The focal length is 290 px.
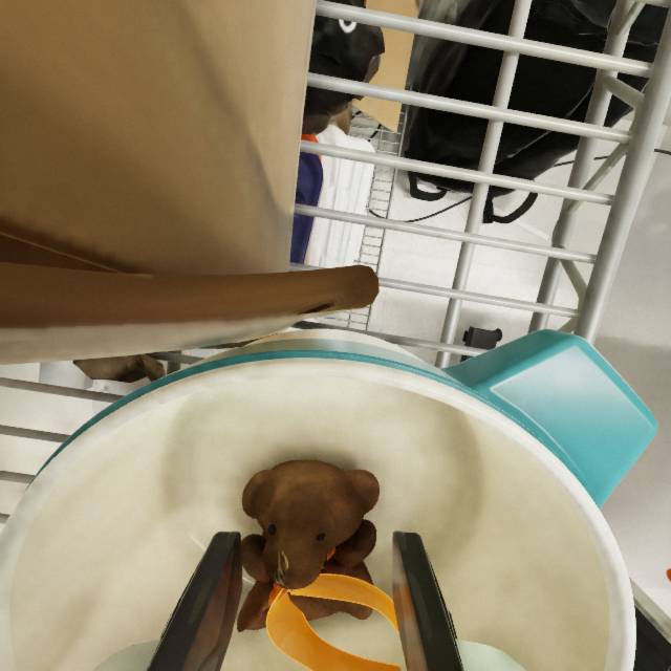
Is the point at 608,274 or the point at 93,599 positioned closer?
the point at 93,599

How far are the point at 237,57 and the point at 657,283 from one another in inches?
48.28

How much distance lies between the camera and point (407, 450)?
4.31 inches

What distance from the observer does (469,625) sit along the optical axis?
9.4 cm

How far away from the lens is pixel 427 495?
0.369ft

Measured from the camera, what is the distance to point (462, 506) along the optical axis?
11.1 cm

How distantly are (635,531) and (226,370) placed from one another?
149.9 centimetres

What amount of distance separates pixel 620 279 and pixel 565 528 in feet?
3.59

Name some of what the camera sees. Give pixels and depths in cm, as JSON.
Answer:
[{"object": "brown plush toy", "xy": [310, 513], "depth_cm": 8.8}]

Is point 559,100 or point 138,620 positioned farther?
point 559,100

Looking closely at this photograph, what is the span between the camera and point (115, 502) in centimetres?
8.2

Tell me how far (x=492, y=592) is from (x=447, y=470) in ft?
0.12

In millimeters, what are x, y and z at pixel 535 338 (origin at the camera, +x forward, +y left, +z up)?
(56, -38, -1)

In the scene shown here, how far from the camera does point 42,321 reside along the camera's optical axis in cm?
2.5

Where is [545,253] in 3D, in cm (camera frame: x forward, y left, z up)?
(10.3, -7.4, 2.9)

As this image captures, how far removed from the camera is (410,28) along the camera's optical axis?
9.2 centimetres

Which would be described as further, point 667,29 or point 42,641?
point 667,29

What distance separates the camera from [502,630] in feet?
0.28
